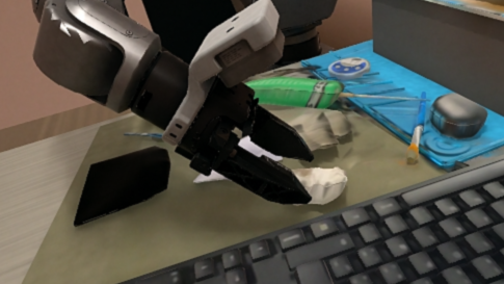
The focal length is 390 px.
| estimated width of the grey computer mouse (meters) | 0.05 |
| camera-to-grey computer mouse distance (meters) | 0.35 |
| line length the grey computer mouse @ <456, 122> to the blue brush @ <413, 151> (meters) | 0.05 |
